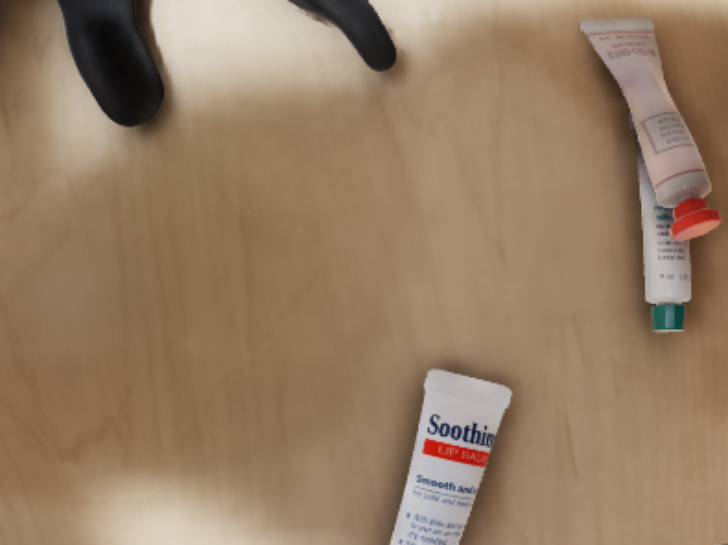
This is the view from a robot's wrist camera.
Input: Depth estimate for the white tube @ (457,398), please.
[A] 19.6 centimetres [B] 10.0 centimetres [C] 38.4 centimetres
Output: A
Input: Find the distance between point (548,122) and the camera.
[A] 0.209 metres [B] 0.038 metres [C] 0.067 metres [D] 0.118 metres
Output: A
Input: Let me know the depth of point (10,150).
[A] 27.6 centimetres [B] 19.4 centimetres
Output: B
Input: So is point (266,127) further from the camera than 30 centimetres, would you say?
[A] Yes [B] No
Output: B
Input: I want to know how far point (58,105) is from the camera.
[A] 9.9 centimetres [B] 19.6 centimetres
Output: B
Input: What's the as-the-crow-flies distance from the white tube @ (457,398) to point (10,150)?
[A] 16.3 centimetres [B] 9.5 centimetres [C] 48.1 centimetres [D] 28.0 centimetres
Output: A
